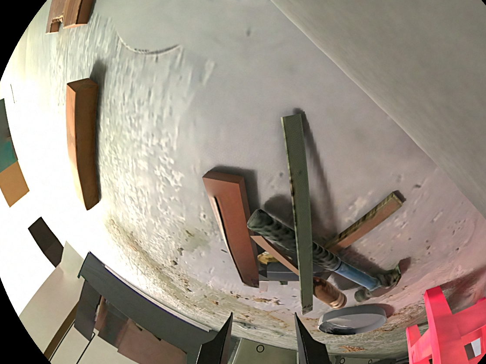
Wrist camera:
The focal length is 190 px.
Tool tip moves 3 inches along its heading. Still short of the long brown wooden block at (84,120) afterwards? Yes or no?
yes
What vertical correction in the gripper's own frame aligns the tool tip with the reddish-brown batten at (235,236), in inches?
down: 0.5 inches
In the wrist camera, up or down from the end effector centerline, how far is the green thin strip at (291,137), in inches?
up: 4.6 inches
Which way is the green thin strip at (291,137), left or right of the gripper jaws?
right
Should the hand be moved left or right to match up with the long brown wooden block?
left
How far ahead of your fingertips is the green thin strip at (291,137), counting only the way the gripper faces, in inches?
3.5 inches
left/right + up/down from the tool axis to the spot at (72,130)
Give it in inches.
left: 12.7 inches / up: 6.1 inches
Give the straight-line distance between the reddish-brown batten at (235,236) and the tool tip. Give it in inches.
6.1 inches
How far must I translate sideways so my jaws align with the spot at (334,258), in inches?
right: 3.7 inches
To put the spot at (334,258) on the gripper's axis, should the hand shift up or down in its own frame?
down
